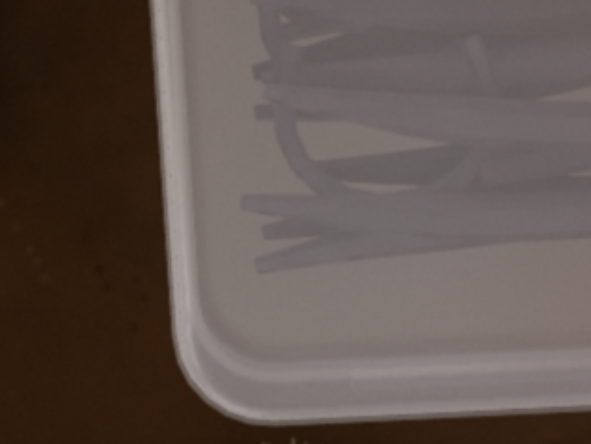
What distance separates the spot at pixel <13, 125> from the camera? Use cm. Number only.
13.3

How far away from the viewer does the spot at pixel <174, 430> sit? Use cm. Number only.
13.9

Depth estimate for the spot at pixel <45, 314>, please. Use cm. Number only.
13.7

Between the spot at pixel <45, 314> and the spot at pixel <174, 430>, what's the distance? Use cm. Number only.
1.7

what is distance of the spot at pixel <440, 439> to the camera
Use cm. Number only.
13.9

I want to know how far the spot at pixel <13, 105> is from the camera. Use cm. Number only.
13.3

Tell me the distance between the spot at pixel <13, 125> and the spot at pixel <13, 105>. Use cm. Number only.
0.2

